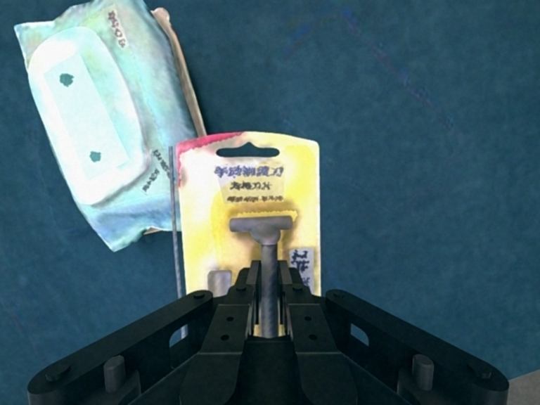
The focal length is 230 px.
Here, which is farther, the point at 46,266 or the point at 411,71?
the point at 46,266

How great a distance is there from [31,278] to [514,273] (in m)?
0.598

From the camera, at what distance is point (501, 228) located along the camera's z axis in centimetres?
27.3

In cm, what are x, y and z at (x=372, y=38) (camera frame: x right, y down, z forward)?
(11.2, -18.0, 24.8)

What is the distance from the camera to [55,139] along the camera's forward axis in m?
0.175

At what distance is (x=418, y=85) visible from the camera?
254 mm

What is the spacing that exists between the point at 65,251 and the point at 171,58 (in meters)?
0.263

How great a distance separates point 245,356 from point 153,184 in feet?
0.506

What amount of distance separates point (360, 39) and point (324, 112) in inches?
3.36

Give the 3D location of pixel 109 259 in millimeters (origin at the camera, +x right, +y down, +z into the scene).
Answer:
(-197, 70, 278)

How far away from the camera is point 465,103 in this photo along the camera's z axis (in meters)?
0.256

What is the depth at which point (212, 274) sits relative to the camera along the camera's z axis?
14.8 centimetres

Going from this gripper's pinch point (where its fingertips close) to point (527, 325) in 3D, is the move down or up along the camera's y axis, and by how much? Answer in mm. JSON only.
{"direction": "down", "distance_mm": 107}

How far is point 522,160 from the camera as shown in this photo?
10.39 inches

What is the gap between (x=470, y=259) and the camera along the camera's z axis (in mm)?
278

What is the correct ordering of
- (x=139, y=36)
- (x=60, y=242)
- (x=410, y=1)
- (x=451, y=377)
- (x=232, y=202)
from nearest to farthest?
(x=451, y=377), (x=232, y=202), (x=139, y=36), (x=410, y=1), (x=60, y=242)

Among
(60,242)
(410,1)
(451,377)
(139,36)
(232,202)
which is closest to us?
(451,377)

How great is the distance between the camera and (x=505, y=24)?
0.246m

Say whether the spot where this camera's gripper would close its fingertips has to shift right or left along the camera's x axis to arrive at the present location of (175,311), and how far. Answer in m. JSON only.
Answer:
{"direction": "left", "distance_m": 0.037}

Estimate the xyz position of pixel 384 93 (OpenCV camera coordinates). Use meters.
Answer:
(0.129, -0.123, 0.255)

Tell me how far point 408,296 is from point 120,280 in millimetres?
360

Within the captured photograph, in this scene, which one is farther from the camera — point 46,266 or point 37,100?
point 46,266

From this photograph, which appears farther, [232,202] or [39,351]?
[39,351]

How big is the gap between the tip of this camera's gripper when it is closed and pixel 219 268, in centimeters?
3.5

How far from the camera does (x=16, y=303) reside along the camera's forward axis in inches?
11.19

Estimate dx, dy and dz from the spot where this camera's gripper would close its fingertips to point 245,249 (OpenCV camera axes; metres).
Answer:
(-0.016, -0.018, 0.006)

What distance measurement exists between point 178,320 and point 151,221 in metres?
0.142
